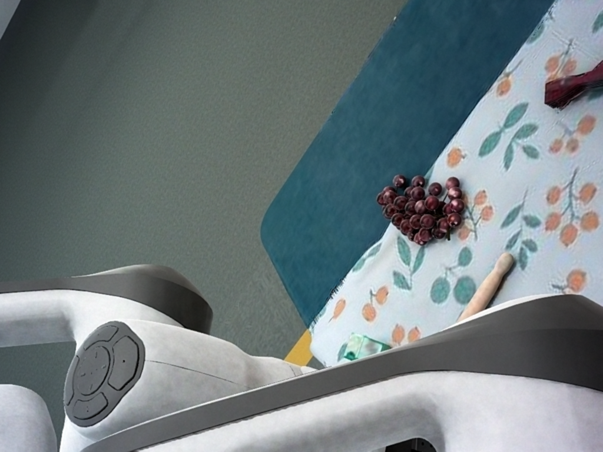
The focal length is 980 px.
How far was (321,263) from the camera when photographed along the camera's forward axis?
4.282 feet

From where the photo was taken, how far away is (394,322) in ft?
3.750

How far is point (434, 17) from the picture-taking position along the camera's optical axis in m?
1.291

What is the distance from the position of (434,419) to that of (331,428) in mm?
44

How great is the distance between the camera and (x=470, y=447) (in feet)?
1.322

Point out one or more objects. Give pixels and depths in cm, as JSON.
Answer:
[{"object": "wooden drumstick", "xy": [478, 299], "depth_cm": 102.3}]

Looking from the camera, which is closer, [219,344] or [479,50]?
[219,344]

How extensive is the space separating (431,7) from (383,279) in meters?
0.382

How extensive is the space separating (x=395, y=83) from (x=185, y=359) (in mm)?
781

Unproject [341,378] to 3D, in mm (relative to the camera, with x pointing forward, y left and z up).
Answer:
(412, -17, -64)

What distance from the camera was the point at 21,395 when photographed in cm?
102.3

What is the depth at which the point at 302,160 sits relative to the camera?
1.436 metres

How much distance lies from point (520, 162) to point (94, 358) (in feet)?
1.971

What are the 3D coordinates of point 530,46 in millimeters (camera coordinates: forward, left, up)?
(1118, -261, 205)

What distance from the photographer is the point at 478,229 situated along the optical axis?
1.083m

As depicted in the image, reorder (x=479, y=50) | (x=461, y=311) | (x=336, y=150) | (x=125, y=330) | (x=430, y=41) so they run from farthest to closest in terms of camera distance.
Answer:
(x=336, y=150) → (x=430, y=41) → (x=479, y=50) → (x=461, y=311) → (x=125, y=330)

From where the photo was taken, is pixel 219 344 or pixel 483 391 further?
pixel 219 344

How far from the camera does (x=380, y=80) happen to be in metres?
1.343
